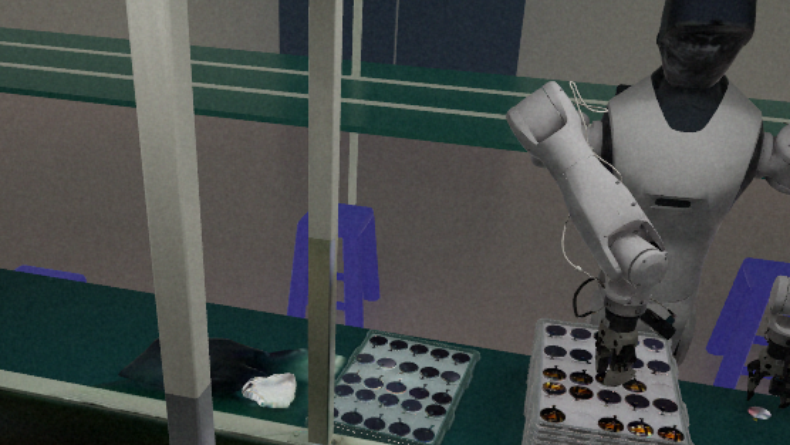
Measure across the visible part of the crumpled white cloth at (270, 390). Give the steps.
True size: about 11.2 cm
Opposite edges: (243, 390), (295, 390)
Size in the image = 295 - 243 = 52 px
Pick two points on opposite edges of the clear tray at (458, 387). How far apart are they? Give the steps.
True size: about 27.4 cm
Opposite edges: (338, 376), (458, 403)
Size in the image = sqrt((458 - 338)^2 + (403 - 376)^2) = 123 px
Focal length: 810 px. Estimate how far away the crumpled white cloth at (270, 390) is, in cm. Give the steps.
Distance = focal length * true size / size in the image = 810 * 11.2 / 52 = 174.5 cm
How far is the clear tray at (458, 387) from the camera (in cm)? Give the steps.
Distance = focal length * true size / size in the image = 810 * 27.4 / 123 = 180.4 cm
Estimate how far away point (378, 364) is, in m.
1.854
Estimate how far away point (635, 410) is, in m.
1.474
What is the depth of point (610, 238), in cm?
144.8
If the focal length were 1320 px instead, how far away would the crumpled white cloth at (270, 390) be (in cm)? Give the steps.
Distance = focal length * true size / size in the image = 1320 * 11.2 / 52 = 284.3 cm
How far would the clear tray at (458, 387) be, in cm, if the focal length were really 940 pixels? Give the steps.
Distance = focal length * true size / size in the image = 940 * 27.4 / 123 = 209.4 cm
